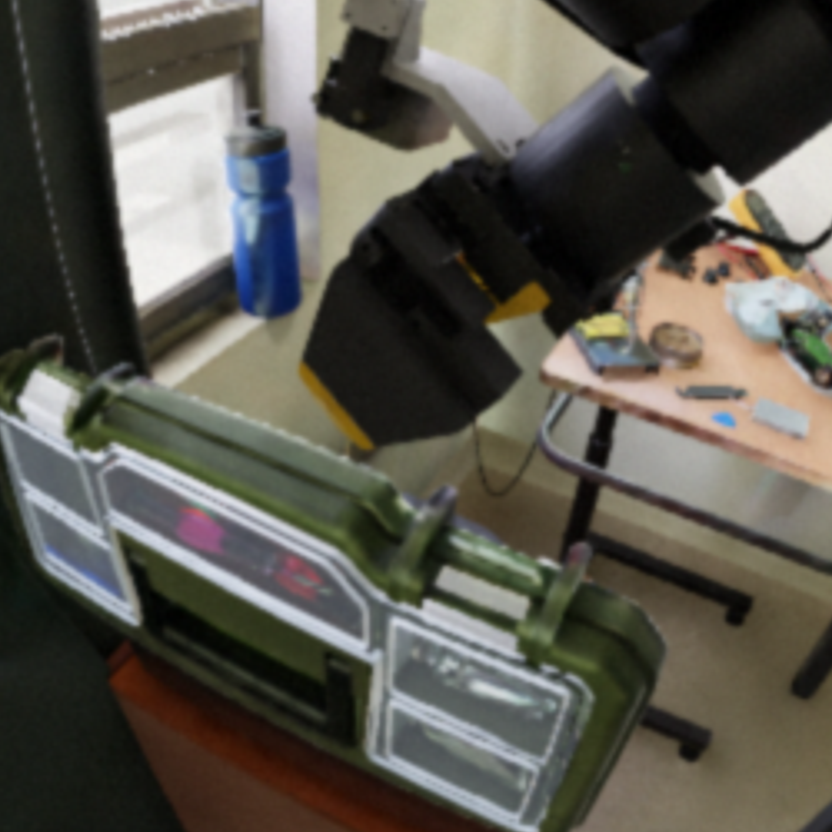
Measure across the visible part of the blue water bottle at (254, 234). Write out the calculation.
Actual size: about 7.2 cm
Opposite edges: (229, 237), (295, 231)
Size in pixels = sqrt((295 - 229)^2 + (237 - 231)^2) = 66 px
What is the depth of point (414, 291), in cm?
21.9
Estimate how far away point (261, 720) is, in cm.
55.5
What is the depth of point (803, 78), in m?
0.17
